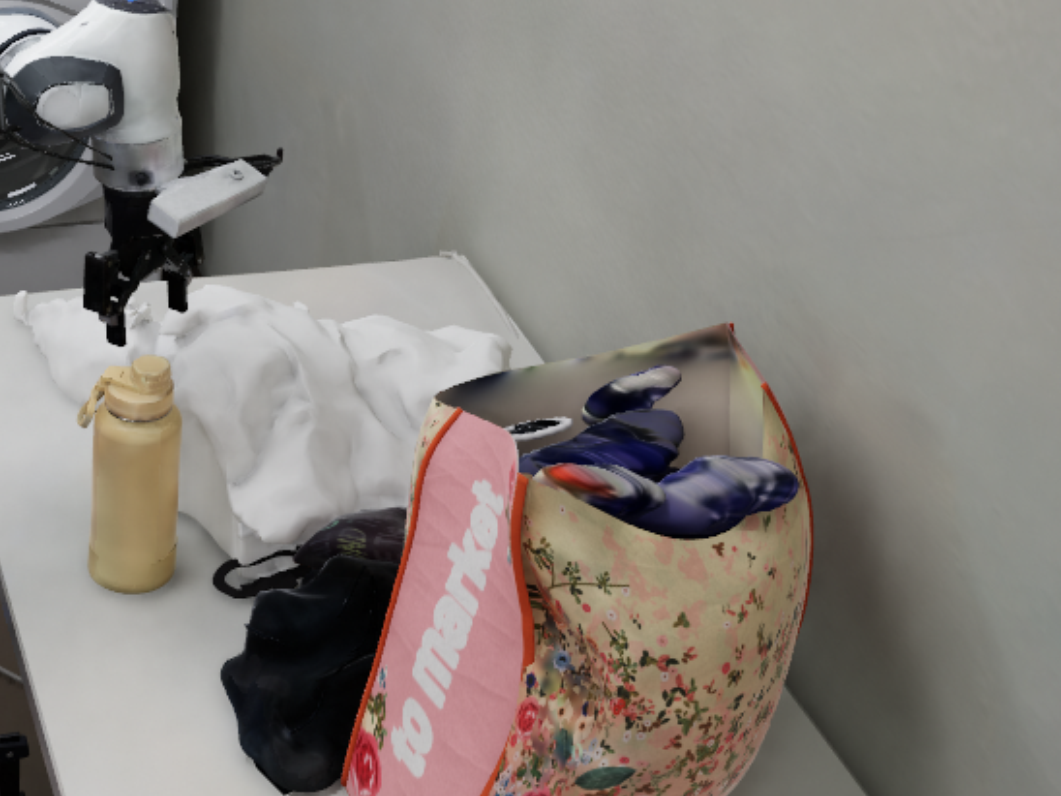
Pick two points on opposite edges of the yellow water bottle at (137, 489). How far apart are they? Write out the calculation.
Physical size ≈ 9.0 cm
Edges: (90, 489), (178, 489)
Size in pixels = 178 − 90 = 88 px
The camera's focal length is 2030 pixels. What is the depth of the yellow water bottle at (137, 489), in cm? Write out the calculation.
Depth = focal length × physical size ÷ size in pixels = 2030 × 9.0 ÷ 88 = 207.6 cm
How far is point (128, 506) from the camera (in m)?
2.085
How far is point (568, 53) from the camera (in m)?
2.508
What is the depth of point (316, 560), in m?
2.087
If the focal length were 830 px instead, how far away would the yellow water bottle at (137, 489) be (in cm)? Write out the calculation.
Depth = focal length × physical size ÷ size in pixels = 830 × 9.0 ÷ 88 = 84.9 cm
